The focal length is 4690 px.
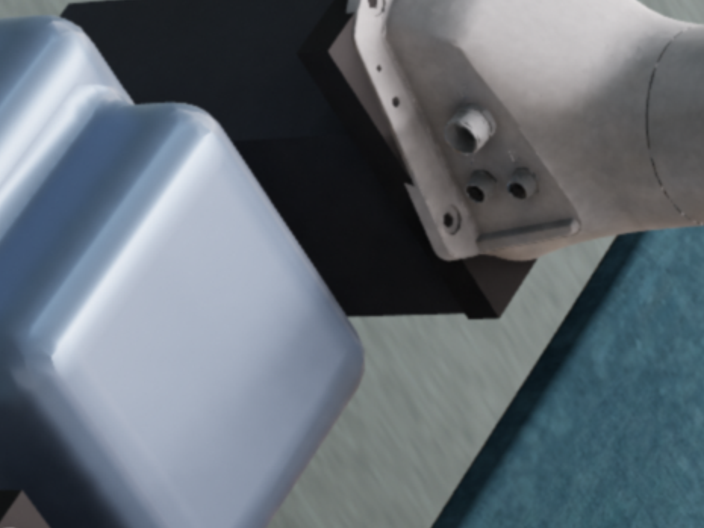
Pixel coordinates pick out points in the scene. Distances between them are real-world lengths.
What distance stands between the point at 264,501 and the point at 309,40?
0.261 meters

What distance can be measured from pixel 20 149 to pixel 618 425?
47.1 centimetres

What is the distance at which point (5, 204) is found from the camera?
2.444 meters

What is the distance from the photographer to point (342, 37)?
2.549m

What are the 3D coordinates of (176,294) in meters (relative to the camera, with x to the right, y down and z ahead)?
(-0.091, 0.016, 2.432)

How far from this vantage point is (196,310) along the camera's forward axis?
2443 mm

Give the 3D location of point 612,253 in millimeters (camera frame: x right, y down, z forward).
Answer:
(155, -6, 2788)

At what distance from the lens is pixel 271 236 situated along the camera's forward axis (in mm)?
2488

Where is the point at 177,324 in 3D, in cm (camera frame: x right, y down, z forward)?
(-9.0, 3.1, 243.2)

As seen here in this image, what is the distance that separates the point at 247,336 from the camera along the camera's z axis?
2472 mm

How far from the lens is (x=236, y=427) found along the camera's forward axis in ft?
8.082

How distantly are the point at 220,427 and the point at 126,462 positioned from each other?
71 millimetres

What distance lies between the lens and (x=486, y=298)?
2634 mm

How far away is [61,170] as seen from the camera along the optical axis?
2462mm

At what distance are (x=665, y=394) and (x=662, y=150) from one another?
29.9 centimetres

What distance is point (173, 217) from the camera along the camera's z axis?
7.979 feet
